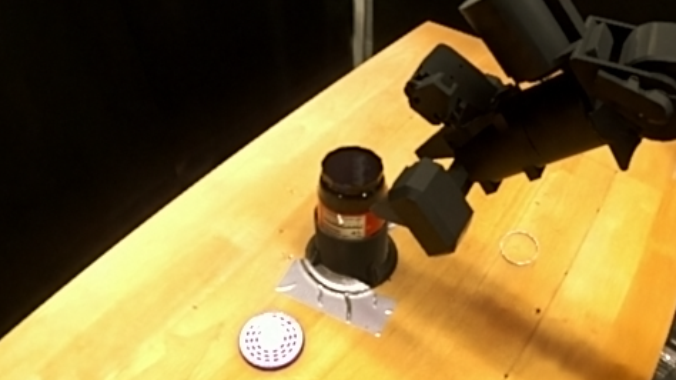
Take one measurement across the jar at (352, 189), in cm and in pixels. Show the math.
Real span ≈ 9.2 cm
Endpoints: (352, 145), (352, 238)
Span in the image = 238 - 145 = 93 px
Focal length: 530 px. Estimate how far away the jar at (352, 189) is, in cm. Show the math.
Depth = focal length · real span / span in the image = 530 · 9.2 / 93 = 52.4 cm
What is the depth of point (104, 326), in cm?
56.1
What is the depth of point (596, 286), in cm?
51.9
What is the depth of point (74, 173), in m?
0.786
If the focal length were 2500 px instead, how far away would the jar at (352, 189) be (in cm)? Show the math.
Depth = focal length · real span / span in the image = 2500 · 9.2 / 93 = 247.3 cm
